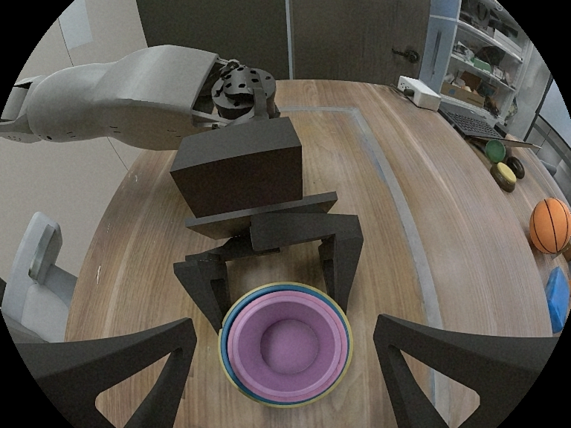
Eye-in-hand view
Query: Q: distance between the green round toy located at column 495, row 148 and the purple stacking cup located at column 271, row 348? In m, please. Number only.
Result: 0.657
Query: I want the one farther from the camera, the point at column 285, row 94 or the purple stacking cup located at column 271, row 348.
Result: point at column 285, row 94
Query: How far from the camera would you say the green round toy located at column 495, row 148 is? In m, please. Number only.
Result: 0.325
